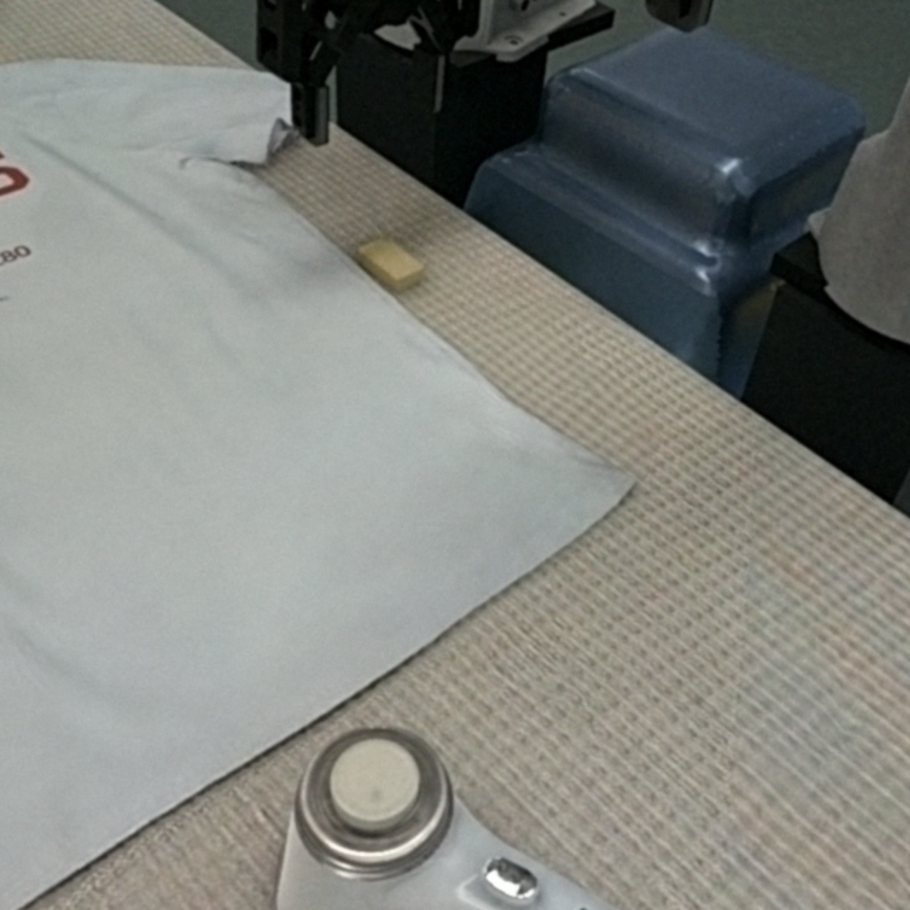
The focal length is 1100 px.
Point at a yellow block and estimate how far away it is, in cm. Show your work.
Pixel: (404, 276)
Edges: (366, 244), (415, 282)
Span in the image = sqrt((415 - 366)^2 + (282 - 244)^2) = 62 px
Physical span ≈ 4.4 cm
Depth = focal length * physical span / span in the image = 1100 * 4.4 / 62 = 78.1 cm
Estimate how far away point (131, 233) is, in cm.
74.9
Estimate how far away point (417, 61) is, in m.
0.675
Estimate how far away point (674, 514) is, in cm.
62.3
